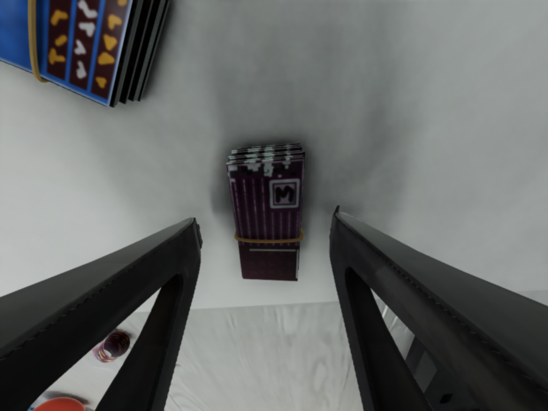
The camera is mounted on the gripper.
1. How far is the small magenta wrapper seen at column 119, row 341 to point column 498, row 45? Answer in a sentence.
The segment joining the small magenta wrapper seen at column 119, row 341 and point column 498, row 45 has a length of 0.226 metres.
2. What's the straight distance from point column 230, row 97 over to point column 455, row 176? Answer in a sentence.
The direct distance between point column 230, row 97 and point column 455, row 176 works out to 0.084 metres.
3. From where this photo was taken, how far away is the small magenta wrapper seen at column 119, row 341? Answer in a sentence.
From where the picture was taken, the small magenta wrapper seen at column 119, row 341 is about 0.147 metres away.
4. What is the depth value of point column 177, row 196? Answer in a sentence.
Along the camera's viewing axis, point column 177, row 196 is 0.088 metres out.
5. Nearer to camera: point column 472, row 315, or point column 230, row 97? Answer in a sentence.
Measured from the camera, the closer of point column 472, row 315 and point column 230, row 97 is point column 472, row 315.
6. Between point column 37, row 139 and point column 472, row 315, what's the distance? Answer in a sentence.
Between point column 37, row 139 and point column 472, row 315, the distance is 0.121 metres.
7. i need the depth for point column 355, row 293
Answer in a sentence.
In camera coordinates, point column 355, row 293 has a depth of 0.064 metres.
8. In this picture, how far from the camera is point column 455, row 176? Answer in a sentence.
Looking through the camera, point column 455, row 176 is about 0.082 metres away.
